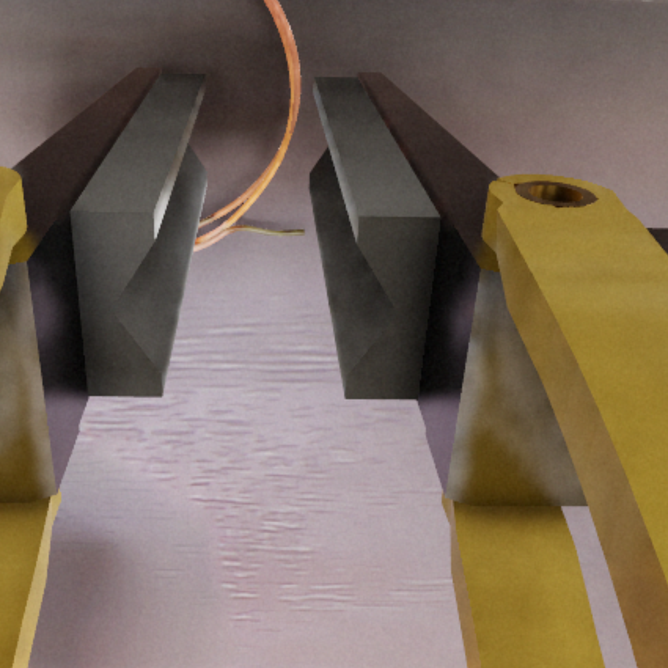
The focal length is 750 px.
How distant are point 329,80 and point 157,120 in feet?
0.126

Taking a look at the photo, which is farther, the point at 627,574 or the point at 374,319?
the point at 374,319

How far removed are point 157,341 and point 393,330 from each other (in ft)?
0.080

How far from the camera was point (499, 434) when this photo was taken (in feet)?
0.208

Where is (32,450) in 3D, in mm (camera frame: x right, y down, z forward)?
(-25, 10, 61)

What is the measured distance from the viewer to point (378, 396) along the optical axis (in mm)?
78

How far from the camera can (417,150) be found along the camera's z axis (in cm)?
8.5

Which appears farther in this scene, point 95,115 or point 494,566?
point 95,115

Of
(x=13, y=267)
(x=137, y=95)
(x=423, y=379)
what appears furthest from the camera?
(x=137, y=95)

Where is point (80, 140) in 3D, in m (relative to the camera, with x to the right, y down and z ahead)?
(-0.029, -0.022, 0.082)

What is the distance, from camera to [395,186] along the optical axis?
0.076 m

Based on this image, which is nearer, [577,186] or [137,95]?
[577,186]

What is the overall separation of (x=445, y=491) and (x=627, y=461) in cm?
3.8

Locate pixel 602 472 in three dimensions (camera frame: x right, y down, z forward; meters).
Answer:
(0.011, 0.006, 0.032)

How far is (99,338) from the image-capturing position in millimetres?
72

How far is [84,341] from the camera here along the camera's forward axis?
0.072 m

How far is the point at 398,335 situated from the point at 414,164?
0.065 ft

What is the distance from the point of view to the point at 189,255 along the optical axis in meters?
0.102

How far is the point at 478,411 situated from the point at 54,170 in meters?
0.046

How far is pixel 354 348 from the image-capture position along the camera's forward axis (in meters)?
0.078

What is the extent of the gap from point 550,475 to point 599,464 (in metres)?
0.035

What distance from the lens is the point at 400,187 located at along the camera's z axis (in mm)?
76

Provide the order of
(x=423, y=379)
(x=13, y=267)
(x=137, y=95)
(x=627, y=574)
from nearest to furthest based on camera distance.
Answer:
(x=627, y=574), (x=13, y=267), (x=423, y=379), (x=137, y=95)
